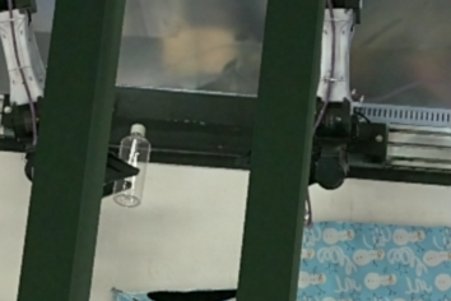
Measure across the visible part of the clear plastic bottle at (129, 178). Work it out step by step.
Actual span ≈ 15.1 cm
Opposite edges: (125, 206), (138, 132)
Apparent span = √((138 − 125)² + (206 − 132)²) = 75 px
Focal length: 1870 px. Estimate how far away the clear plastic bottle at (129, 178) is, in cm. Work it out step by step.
Depth = focal length × actual span / apparent span = 1870 × 15.1 / 75 = 376.5 cm
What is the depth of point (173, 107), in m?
3.968
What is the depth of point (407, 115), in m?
3.938
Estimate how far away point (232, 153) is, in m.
3.945
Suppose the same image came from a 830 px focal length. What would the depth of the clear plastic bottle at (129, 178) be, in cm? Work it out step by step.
Depth = focal length × actual span / apparent span = 830 × 15.1 / 75 = 167.1 cm
